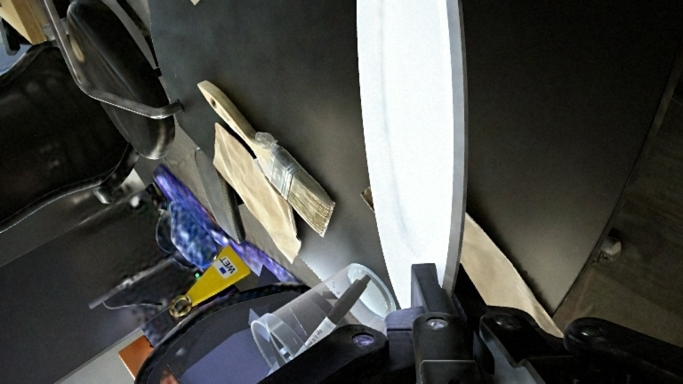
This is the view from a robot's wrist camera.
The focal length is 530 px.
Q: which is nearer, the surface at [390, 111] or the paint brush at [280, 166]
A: surface at [390, 111]
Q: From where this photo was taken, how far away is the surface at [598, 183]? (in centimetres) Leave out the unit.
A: 26.4
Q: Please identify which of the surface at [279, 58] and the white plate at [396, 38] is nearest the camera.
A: white plate at [396, 38]
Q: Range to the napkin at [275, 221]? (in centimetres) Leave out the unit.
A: 61.1
